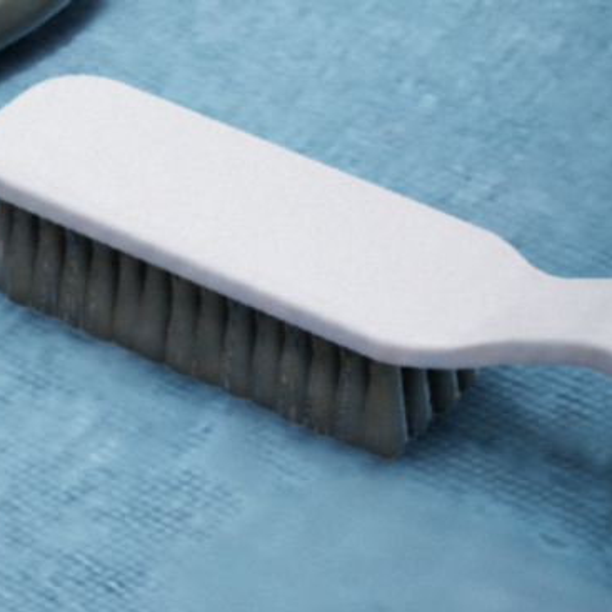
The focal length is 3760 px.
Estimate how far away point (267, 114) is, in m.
0.73
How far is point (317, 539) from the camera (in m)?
0.63
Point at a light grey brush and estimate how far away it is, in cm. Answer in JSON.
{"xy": [90, 220], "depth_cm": 65.0}
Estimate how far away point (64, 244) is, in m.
0.67
